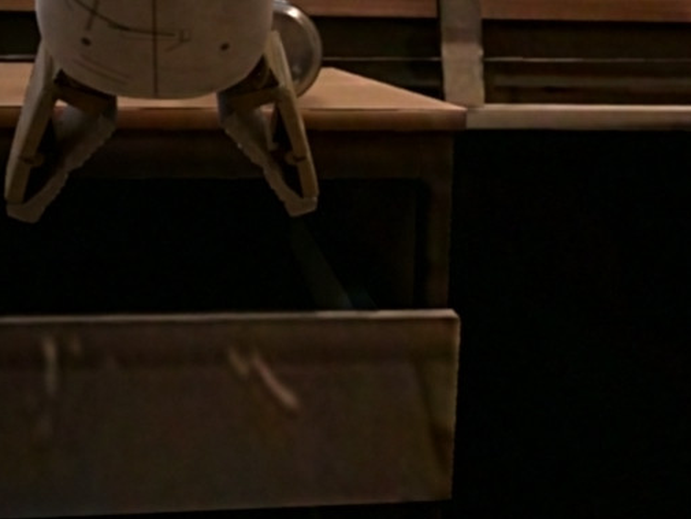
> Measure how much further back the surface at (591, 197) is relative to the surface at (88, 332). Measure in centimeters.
Approximately 71.7 cm
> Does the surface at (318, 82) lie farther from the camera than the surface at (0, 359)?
Yes
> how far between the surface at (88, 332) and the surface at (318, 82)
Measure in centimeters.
Approximately 37.7 cm
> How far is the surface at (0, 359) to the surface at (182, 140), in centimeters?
Approximately 17.4 cm
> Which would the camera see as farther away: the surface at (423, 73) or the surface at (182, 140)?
The surface at (423, 73)
